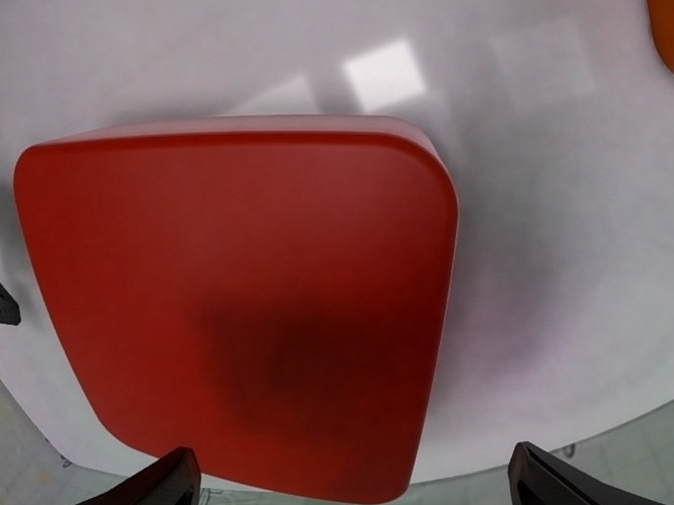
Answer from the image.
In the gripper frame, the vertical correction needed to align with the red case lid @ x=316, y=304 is 1.7 in up.
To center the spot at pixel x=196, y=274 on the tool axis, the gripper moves 2.1 in left and 2.0 in up.
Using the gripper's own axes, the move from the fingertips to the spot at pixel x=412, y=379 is 0.7 in right, 0.6 in up and 1.2 in forward.
